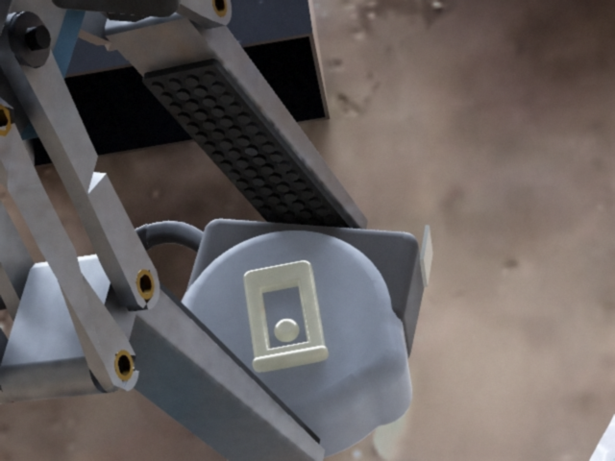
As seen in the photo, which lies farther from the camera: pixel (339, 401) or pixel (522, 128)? pixel (522, 128)
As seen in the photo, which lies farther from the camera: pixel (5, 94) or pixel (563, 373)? pixel (563, 373)
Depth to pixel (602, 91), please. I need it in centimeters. 52.8
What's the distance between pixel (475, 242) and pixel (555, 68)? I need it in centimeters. 6.9
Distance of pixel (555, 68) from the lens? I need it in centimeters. 53.6
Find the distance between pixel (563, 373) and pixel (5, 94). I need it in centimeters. 21.5
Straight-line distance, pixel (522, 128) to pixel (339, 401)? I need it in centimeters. 15.6
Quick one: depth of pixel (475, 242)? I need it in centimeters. 50.4
